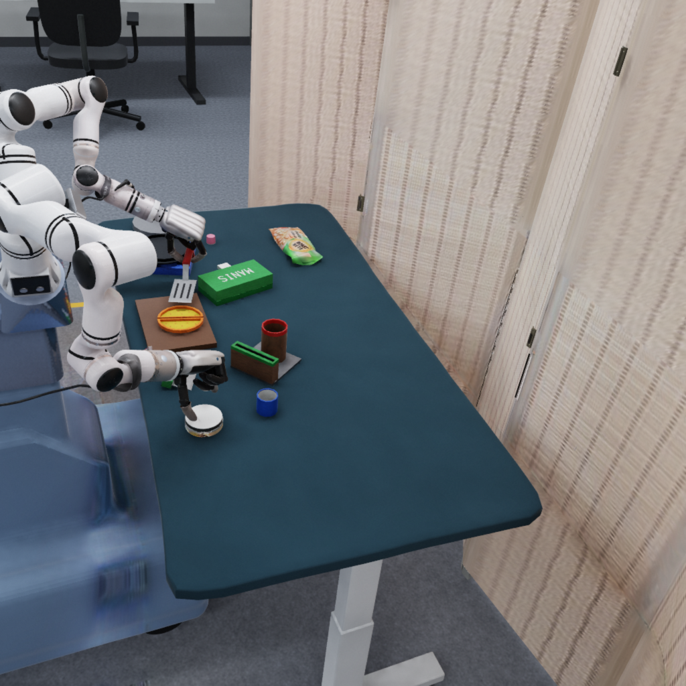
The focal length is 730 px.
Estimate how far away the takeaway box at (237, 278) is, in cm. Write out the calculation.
Physical span ~ 18.8 cm
Opposite edges: (199, 291), (267, 269)
Span in pixels = sqrt((267 - 199)**2 + (291 - 269)**2) = 71 px
Depth = focal length * physical span / span in pixels = 730 * 18.8 / 71 = 193.3 cm
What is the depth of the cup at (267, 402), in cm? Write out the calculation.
Physical span ~ 6.0 cm
Opposite edges: (267, 388), (267, 416)
Span in pixels = 416 - 388 = 28 px
Depth = focal length * physical span / span in pixels = 730 * 6.0 / 28 = 156.4 cm
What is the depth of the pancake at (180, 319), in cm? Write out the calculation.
Physical span ~ 10.8 cm
Opposite edges: (157, 319), (203, 319)
Span in pixels = 203 - 157 = 46 px
Depth = focal length * physical span / span in pixels = 730 * 10.8 / 46 = 171.4 cm
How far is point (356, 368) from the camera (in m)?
1.70
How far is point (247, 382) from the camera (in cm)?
162.1
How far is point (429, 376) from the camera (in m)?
1.70
